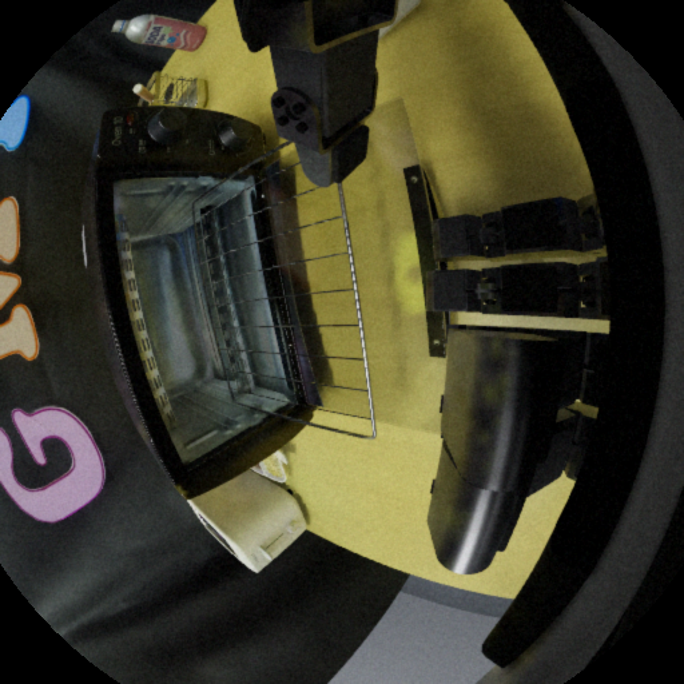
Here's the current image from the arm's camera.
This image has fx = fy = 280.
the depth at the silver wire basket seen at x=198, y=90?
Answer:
28cm
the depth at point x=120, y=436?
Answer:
54cm
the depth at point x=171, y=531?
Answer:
57cm
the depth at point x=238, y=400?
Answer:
34cm
